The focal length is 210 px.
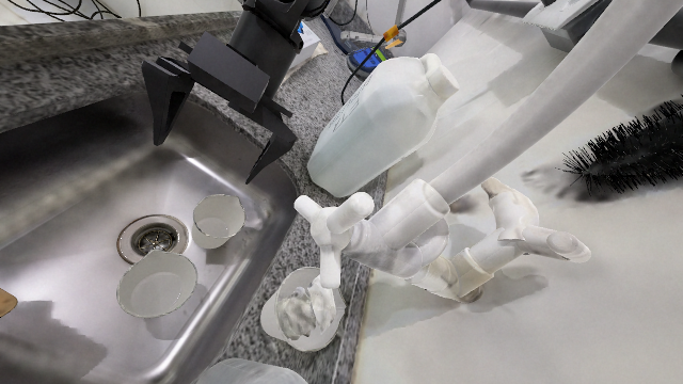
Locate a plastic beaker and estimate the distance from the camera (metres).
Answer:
(139, 298), 0.322 metres

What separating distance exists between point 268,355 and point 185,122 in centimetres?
43.5

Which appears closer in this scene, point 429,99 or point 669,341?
point 669,341

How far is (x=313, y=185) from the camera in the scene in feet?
1.448

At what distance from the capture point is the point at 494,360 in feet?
0.464

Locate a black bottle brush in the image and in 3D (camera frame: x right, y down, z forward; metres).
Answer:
(653, 139), at (0.194, -0.033, 0.132)

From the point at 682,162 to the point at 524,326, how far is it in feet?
0.448

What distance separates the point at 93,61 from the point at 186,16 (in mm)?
201

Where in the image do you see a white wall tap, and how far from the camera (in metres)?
(459, 277), 0.157 metres

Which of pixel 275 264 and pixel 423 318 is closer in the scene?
pixel 423 318

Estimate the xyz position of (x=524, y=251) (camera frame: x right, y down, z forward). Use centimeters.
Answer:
(11.9, 3.8, 13.8)

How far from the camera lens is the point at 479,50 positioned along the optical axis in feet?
1.694

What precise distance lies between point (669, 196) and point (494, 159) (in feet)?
0.412

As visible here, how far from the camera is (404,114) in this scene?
0.987ft

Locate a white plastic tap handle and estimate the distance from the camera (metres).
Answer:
[332, 237], 0.110 metres

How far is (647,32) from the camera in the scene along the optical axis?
2.83 inches

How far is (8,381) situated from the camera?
219mm

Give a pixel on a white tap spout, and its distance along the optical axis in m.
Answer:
[594,72], 0.080 m

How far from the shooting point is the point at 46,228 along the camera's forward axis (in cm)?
29.7

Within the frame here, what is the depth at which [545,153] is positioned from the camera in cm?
20.9

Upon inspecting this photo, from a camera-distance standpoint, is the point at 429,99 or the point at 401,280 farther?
the point at 429,99

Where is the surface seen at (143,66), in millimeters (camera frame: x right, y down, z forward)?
(-159, -101, 170)

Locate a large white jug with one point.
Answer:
[408,111]
